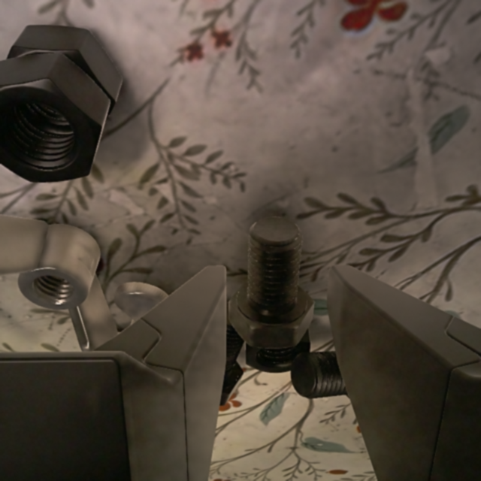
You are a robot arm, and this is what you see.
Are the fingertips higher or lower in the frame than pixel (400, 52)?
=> Lower.
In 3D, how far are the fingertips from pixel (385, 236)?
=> 4.9 cm.
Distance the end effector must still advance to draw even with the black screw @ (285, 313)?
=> 2.2 cm.
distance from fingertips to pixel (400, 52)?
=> 5.7 cm.
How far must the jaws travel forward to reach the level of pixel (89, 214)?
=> 3.1 cm.
